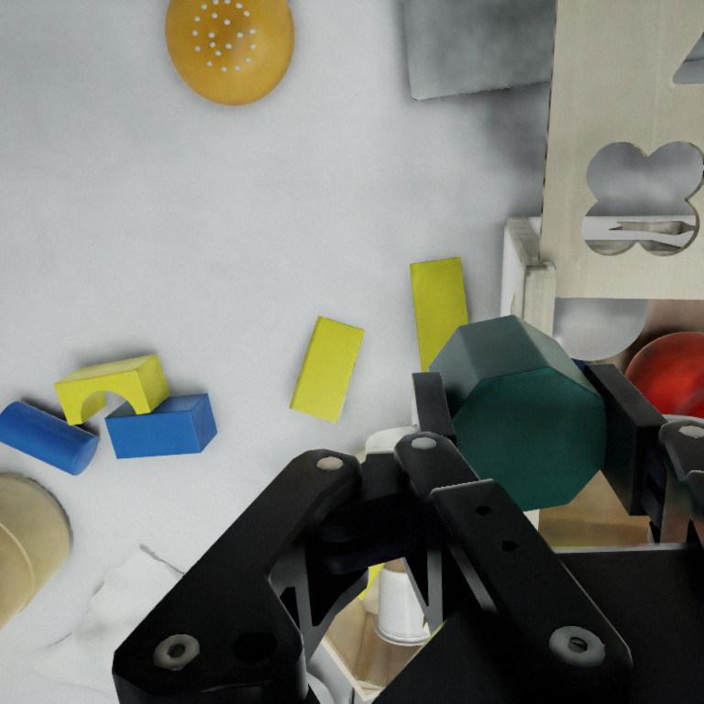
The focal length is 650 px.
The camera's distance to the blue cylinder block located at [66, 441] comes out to 43.2 centimetres.
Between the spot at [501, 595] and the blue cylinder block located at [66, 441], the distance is 41.1 centimetres.
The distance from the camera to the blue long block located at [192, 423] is 40.4 centimetres.
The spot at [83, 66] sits 37.4 centimetres from the camera.
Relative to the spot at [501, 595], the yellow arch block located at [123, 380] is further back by 32.3 centimetres.
